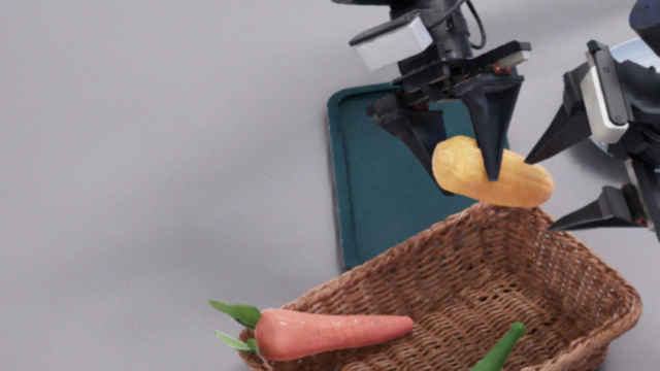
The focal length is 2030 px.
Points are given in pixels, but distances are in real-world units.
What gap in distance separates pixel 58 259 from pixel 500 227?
406 mm

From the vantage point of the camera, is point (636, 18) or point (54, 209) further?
point (54, 209)

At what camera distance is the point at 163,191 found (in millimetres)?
1885

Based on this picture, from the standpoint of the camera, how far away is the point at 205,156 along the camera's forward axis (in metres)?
1.918

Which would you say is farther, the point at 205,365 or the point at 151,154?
the point at 151,154

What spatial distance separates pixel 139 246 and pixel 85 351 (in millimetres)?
135

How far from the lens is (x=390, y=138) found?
6.218 ft

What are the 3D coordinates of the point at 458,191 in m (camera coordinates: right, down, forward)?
(0.101, 0.004, 1.602)

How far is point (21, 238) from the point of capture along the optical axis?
185.8 cm

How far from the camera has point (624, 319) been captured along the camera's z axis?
1592 mm

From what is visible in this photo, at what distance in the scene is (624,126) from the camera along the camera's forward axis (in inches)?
57.47

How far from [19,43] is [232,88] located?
253 mm

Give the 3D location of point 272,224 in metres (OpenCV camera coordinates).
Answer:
(-0.052, 0.035, 1.831)

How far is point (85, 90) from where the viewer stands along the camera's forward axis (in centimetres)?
202.2

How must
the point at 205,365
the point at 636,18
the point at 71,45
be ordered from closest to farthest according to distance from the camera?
the point at 636,18, the point at 205,365, the point at 71,45

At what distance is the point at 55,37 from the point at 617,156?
78.0cm

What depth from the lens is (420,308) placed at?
1695mm

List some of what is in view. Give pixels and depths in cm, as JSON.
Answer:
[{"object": "green vegetable", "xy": [505, 349], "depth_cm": 159.5}, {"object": "corn", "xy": [528, 180], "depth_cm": 163.4}, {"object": "carrot", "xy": [279, 326], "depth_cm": 160.4}]
